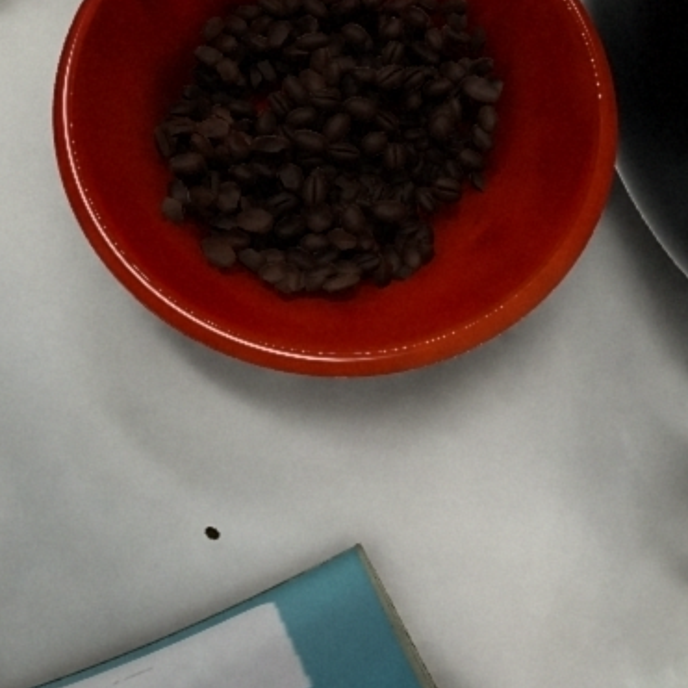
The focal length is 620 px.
Please tell me whether point (132, 54) or point (149, 438) is farther from the camera.
(A) point (149, 438)
(B) point (132, 54)
A
Tell me the distance from the viewpoint to point (310, 547).
(A) 209 millimeters
(B) 145 millimeters
(C) 101 millimeters
A
I'd like the distance from the camera to point (340, 312).
(A) 126 millimeters
(B) 182 millimeters
(C) 375 millimeters
(D) 261 millimeters
B
In this picture, how far from the camera is point (486, 470)?
(A) 108 millimeters
(B) 152 millimeters
(C) 302 millimeters
(D) 214 millimeters
D
Quick one: depth of point (301, 360)?
(A) 151 millimeters
(B) 318 millimeters
A
